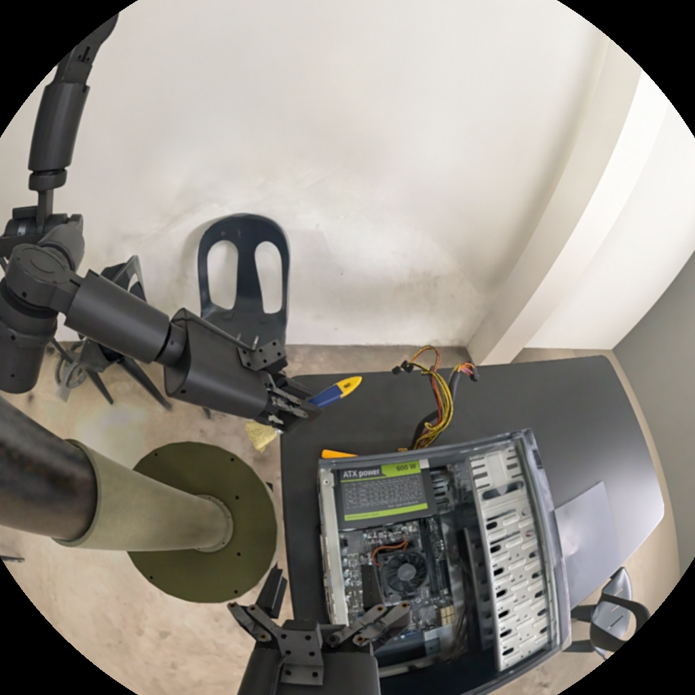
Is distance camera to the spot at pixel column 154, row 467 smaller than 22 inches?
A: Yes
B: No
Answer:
B: No
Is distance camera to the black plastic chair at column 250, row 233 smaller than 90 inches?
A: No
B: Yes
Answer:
B: Yes
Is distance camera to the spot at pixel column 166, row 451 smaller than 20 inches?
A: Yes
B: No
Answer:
B: No
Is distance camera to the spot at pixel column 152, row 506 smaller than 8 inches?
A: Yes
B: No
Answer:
B: No
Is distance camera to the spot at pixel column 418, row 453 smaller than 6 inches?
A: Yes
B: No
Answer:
B: No
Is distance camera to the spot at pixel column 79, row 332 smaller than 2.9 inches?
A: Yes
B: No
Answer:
B: No
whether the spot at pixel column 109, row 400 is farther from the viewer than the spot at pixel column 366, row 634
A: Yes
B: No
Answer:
A: Yes
